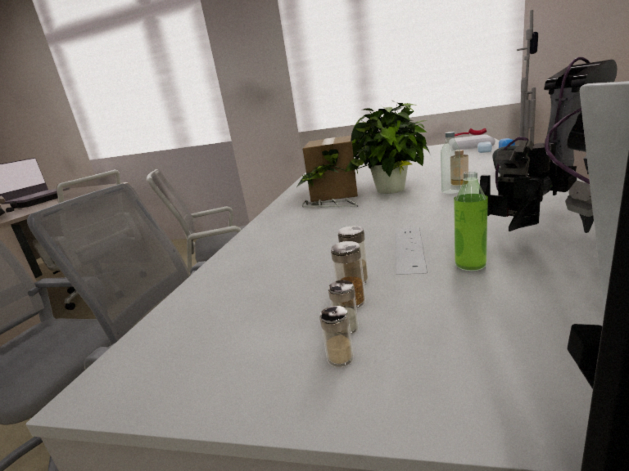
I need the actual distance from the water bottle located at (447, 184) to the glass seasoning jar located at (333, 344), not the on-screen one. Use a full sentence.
The straight-line distance between the water bottle located at (447, 184) and the glass seasoning jar located at (333, 344) is 984 mm.

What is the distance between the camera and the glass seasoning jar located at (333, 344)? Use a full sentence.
The distance from the camera to the glass seasoning jar located at (333, 344) is 537 mm.

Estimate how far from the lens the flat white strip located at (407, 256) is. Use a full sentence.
Relative to the camera, the flat white strip located at (407, 256) sits at a depth of 887 mm.

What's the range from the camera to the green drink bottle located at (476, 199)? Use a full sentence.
The green drink bottle located at (476, 199) has a depth from the camera of 718 mm.

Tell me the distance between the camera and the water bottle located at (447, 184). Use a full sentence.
The range from the camera to the water bottle located at (447, 184) is 1329 mm.

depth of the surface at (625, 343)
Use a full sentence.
The estimated depth of the surface at (625, 343) from the camera is 176 mm.

